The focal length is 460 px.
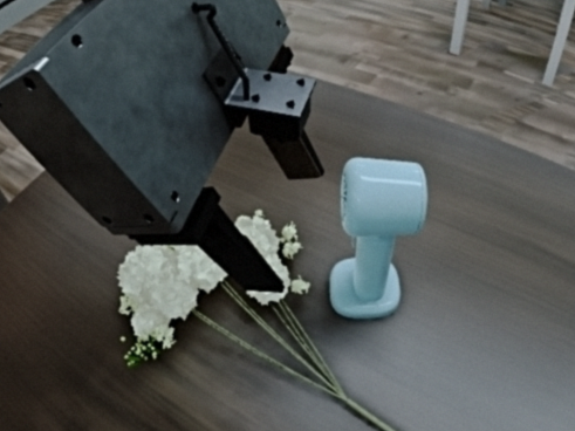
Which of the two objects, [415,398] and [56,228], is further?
[56,228]

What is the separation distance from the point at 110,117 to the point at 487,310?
41.9cm

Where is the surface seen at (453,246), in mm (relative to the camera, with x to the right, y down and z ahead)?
(187, 35, 497)

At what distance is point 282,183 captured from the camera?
1.899 ft

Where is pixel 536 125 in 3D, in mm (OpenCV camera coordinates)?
(1055, -382, 1743)

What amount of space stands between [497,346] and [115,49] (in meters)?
0.423

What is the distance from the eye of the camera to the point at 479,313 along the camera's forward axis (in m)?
0.441

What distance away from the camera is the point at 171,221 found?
17.2 centimetres

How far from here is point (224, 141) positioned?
0.657ft

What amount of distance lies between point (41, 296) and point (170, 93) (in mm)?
427

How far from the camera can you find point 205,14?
0.623ft

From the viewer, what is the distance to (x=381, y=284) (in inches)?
16.59

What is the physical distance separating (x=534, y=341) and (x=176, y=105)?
41.5 centimetres

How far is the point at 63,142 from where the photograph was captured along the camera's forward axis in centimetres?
14.8

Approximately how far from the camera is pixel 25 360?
437 mm

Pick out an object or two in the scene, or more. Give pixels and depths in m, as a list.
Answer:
- light blue handheld fan (382, 206): 0.333 m

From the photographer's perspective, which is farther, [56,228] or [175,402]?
[56,228]

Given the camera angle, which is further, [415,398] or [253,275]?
[415,398]
